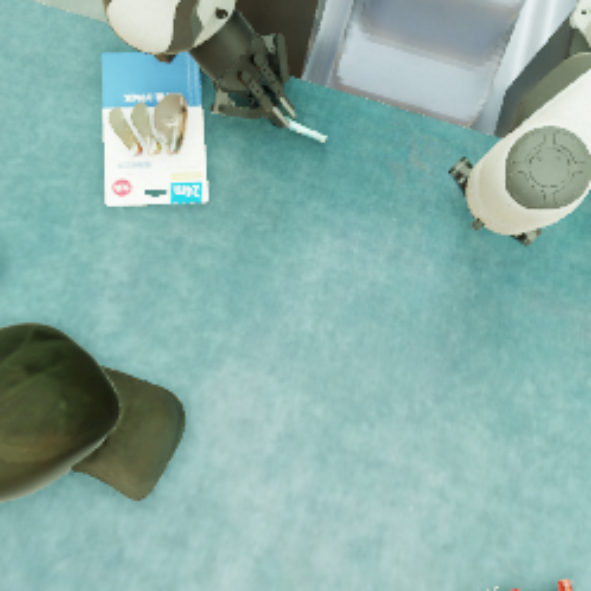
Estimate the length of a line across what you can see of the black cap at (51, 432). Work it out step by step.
Physical span ≈ 15.8 cm
Edge pixels: (31, 493), (80, 346)
Apparent span = √((80 - 31)² + (493 - 346)²) = 155 px
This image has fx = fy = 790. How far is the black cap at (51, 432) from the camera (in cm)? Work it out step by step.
Distance from the camera = focal length · physical span / apparent span = 790 · 15.8 / 155 = 80.5 cm
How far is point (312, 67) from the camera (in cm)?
143.4
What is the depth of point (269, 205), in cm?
98.4
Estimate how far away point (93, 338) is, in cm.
92.0
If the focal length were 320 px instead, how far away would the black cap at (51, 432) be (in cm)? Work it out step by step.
Distance from the camera = focal length · physical span / apparent span = 320 · 15.8 / 155 = 32.6 cm
